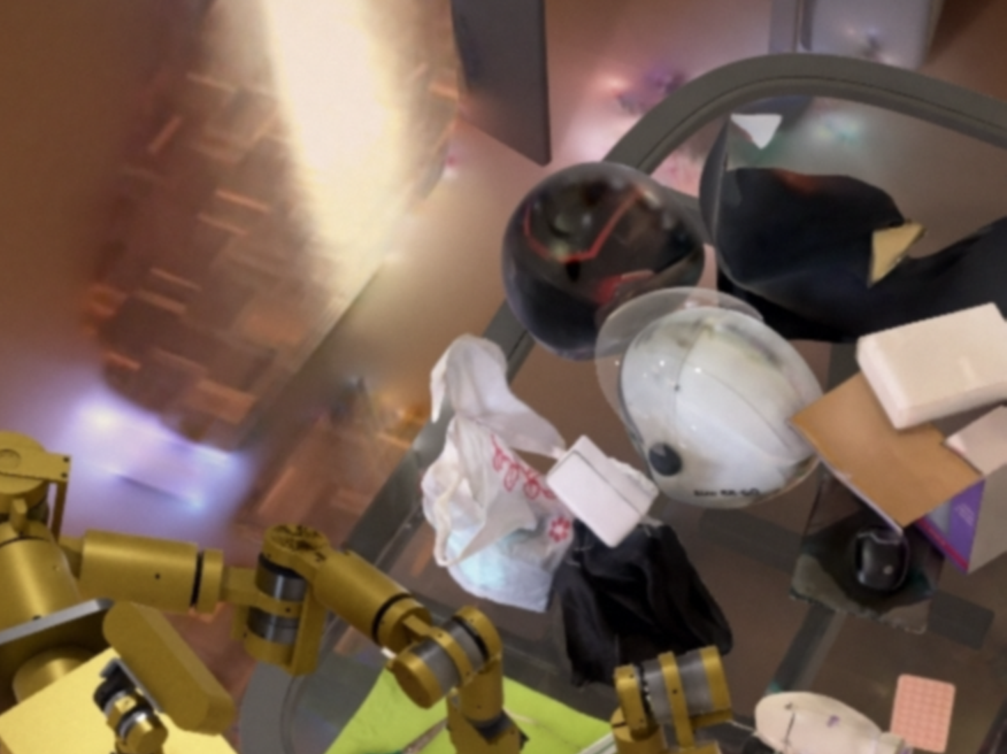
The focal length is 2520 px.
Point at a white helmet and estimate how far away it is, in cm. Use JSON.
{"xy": [694, 404], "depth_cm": 315.1}
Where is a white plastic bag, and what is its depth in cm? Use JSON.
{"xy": [531, 531], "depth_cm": 318.3}
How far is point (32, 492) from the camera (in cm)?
268.5
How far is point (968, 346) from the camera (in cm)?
311.7
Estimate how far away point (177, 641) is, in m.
2.323
